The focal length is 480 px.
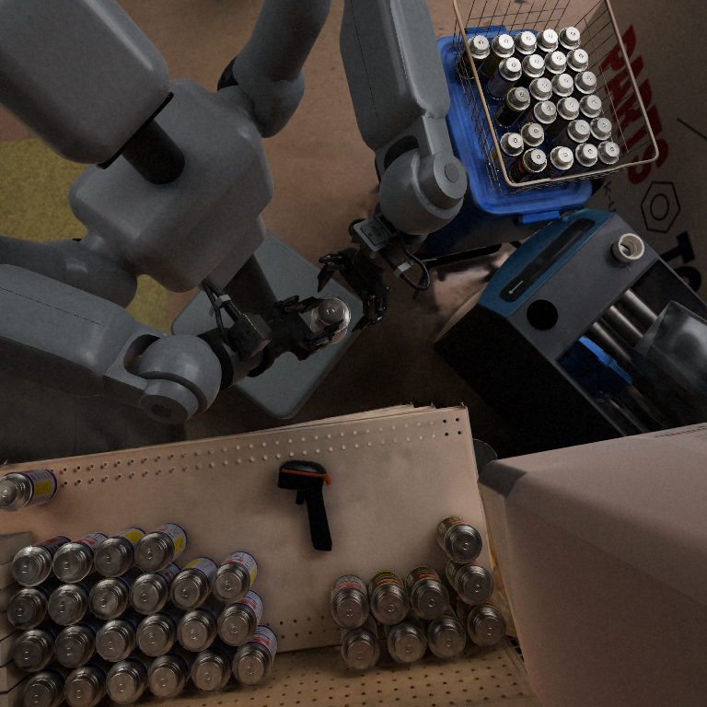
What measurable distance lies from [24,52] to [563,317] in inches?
50.21

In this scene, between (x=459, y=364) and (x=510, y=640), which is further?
(x=459, y=364)

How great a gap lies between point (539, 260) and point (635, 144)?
912 millimetres

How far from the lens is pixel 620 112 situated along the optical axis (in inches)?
75.51

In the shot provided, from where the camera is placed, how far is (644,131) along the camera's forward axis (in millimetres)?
1809

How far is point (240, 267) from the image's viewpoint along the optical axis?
1100 mm

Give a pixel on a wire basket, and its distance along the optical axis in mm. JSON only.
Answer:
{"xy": [456, 10], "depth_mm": 1224}

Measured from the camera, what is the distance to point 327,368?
73.34 inches

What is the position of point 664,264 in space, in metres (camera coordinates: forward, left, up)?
(1.359, -0.880, 0.252)

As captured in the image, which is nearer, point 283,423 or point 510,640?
point 510,640

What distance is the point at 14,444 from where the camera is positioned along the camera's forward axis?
1081 millimetres

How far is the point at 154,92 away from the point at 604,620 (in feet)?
1.97

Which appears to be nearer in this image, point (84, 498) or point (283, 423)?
point (84, 498)

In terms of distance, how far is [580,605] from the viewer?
34.0cm

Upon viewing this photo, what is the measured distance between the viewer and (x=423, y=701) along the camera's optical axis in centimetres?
71.1

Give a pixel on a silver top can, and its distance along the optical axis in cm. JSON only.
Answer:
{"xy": [25, 563], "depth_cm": 80.5}

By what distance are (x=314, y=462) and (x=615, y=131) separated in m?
1.92

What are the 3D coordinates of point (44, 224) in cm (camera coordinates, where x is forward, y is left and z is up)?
(216.5, 139.4, 58.4)

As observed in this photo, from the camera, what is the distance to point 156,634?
792 mm
